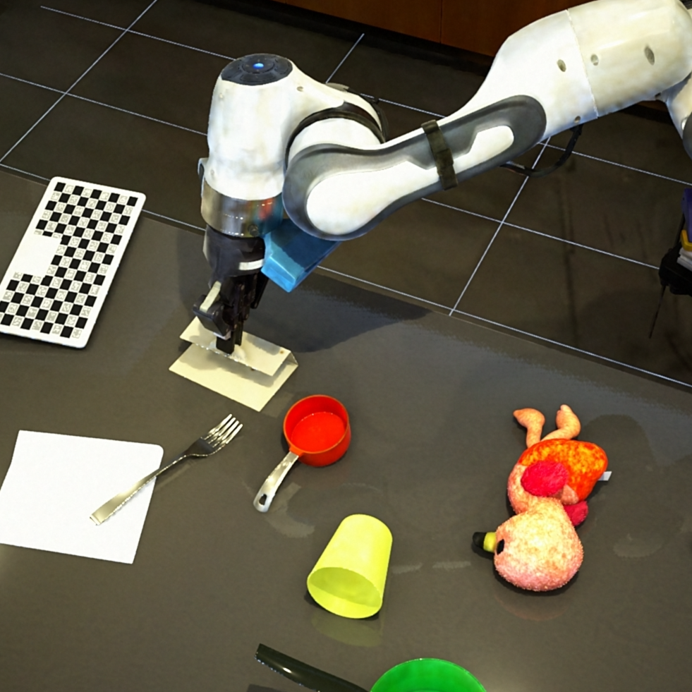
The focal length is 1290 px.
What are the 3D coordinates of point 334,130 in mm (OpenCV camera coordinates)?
(-12, -208, 1246)

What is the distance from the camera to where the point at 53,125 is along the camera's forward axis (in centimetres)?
327.4

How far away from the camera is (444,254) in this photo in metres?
2.94

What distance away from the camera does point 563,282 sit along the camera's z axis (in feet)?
9.43

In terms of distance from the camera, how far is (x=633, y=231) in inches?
117.17

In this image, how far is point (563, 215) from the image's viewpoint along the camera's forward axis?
3.02 m

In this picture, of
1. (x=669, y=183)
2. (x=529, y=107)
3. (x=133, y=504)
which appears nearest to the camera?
(x=529, y=107)

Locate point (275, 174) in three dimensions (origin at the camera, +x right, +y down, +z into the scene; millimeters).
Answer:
(-72, -175, 1312)

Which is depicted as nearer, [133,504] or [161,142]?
[133,504]

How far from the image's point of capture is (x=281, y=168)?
131.2cm

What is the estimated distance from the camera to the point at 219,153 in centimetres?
129.0

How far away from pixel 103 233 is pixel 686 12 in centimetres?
79.5

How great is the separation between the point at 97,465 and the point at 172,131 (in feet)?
6.37

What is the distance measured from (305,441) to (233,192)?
1.000 ft

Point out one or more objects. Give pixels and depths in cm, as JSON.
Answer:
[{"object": "silver utensil", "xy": [105, 510], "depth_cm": 139.0}, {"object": "yellow-green cup", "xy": [364, 555], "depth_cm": 127.6}, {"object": "cream folded sheet", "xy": [245, 365], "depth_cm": 152.9}, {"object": "checkerboard sheet", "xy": [25, 302], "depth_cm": 158.0}, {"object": "red cup", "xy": [324, 419], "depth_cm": 145.8}]

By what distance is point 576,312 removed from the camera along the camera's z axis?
9.224 ft

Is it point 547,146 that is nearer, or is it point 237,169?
point 237,169

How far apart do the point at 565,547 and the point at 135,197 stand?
77.0 cm
